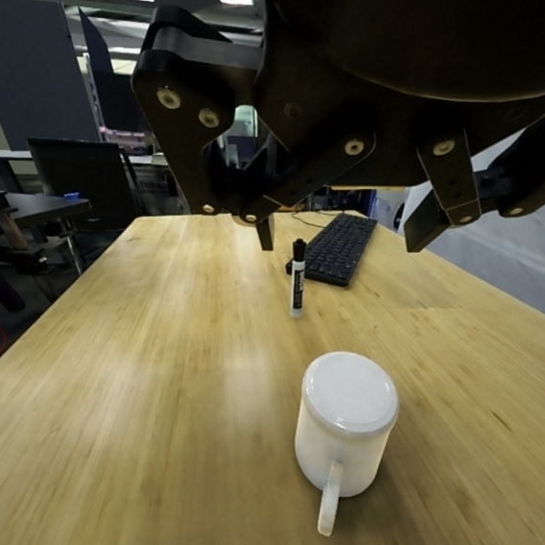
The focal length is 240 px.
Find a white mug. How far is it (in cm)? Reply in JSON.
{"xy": [355, 418], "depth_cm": 15.0}
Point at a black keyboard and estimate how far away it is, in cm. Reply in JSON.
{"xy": [345, 253], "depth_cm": 52.6}
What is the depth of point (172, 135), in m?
0.071
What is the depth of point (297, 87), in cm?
6.0
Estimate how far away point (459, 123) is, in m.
0.065
